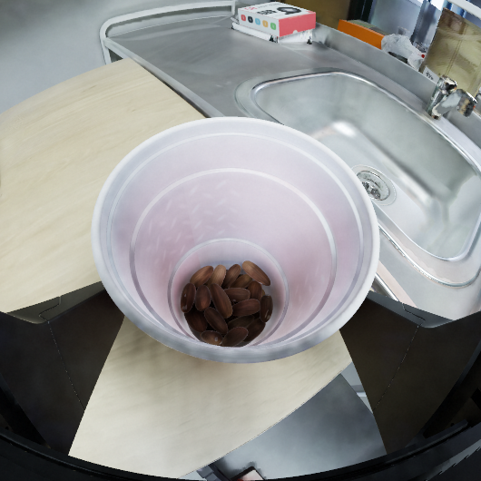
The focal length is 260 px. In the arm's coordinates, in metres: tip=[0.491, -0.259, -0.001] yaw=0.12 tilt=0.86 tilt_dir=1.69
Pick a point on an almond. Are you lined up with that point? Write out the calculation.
Almond: at (222, 304)
Going straight down, the gripper lands at: (226, 326)
Error right in the image ≈ -0.003 m
Error up in the image ≈ 0.009 m
Image right, in the arm's axes = (cos(yaw), sin(yaw)) = (cos(0.12), sin(0.12)) = (0.993, 0.120)
Image up, in the arm's axes = (-sin(yaw), cos(yaw)) = (-0.120, 0.993)
Move = error right × image right + error up × image up = -0.003 × (0.993, 0.120) + 0.009 × (-0.120, 0.993) = (-0.004, 0.009) m
Target = tip + move = (0.491, -0.259) + (-0.004, 0.009) = (0.487, -0.250) m
Length of the move = √((-0.004)² + 0.009²) = 0.010 m
Lined up (within 0.02 m)? 0.010 < 0.02, so yes
